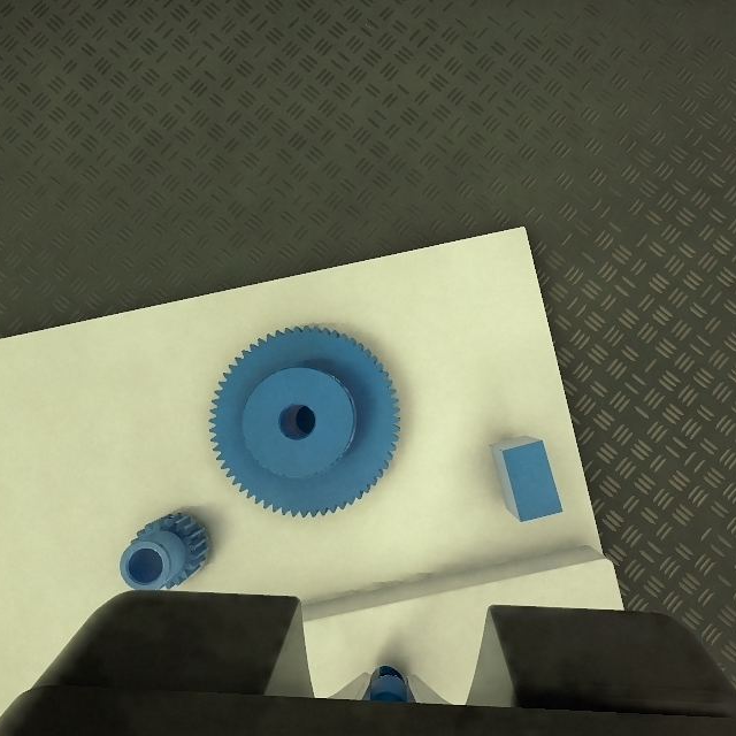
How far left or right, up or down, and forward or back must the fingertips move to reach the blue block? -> It needs 4 centimetres right, 5 centimetres up and 1 centimetre forward.
